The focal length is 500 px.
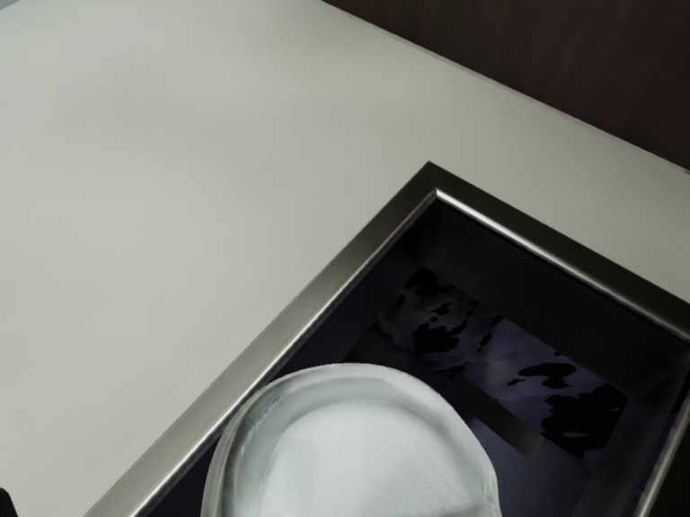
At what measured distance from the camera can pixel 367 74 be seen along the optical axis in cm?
34.4

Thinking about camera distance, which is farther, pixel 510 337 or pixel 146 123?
pixel 510 337

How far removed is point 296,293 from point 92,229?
12.2 cm

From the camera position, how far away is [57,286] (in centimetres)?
25.7

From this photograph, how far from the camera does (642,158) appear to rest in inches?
11.75

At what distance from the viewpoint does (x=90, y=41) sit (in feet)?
1.214

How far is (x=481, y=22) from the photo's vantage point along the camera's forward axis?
1.030ft

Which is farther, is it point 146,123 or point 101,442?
point 146,123

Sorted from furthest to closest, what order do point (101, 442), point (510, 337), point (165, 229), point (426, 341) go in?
point (426, 341)
point (510, 337)
point (165, 229)
point (101, 442)

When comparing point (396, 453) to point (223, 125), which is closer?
point (396, 453)

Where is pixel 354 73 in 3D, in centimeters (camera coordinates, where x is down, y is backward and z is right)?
(-12.7, -34.6, 0.6)

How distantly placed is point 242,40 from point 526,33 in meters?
0.197

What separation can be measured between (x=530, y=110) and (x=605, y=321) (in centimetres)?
14.2

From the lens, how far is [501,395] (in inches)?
21.51

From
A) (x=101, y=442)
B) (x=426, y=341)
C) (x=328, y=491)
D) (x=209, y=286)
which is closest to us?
(x=328, y=491)

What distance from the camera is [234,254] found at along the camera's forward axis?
266 mm

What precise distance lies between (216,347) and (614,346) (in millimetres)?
210

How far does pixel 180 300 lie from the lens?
25.2 cm

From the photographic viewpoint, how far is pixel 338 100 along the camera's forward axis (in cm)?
33.0

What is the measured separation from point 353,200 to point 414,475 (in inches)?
6.87

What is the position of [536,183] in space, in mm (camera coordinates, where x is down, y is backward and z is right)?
(-43, -289, 110)

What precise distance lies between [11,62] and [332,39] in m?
0.230

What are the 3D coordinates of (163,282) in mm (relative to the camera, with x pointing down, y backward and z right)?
(12, -258, -93)
